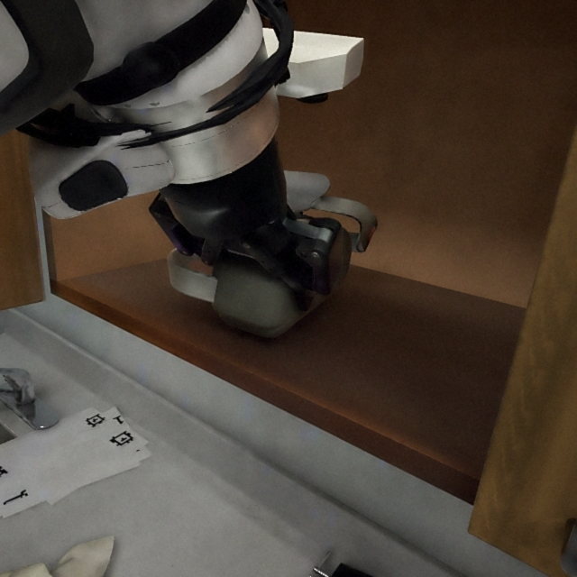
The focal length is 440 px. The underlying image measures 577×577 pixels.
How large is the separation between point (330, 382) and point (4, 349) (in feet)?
4.49

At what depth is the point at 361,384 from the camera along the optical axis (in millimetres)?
323

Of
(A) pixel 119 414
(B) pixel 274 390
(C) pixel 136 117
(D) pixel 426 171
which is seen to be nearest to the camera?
(C) pixel 136 117

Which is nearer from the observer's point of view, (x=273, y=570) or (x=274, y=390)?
(x=274, y=390)

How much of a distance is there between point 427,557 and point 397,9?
29.27 inches

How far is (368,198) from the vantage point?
23.22 inches

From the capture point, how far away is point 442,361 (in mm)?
366

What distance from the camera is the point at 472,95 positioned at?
0.49 metres

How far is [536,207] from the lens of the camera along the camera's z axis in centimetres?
47.6

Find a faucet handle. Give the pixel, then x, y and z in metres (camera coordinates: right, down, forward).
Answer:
(12,374), at (-0.640, 0.199, 1.030)

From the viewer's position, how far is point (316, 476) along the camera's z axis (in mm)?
773

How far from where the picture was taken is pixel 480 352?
1.277ft

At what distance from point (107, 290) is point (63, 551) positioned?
0.55 metres

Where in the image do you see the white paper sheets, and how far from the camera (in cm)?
(98, 438), 100.2 cm

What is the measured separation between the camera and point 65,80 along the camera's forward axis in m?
0.15

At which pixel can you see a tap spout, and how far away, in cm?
(24,398), 106.8 cm

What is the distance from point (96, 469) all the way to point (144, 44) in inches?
37.29

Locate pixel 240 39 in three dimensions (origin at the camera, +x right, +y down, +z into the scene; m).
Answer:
(-0.019, -0.100, 0.179)

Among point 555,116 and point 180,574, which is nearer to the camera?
point 555,116

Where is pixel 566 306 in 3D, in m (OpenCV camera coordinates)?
(0.111, 0.007, 0.178)
